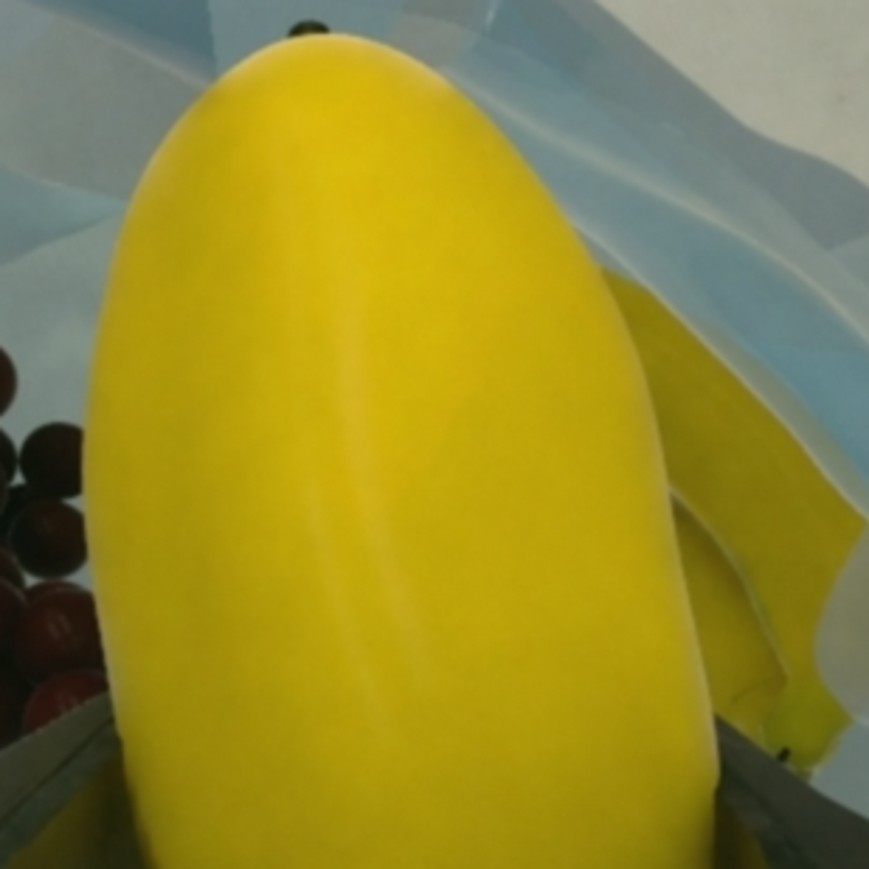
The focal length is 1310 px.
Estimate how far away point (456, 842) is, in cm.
9.5
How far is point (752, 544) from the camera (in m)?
0.295
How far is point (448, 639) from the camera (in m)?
0.099
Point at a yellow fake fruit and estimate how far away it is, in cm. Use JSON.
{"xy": [327, 679], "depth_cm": 9.7}
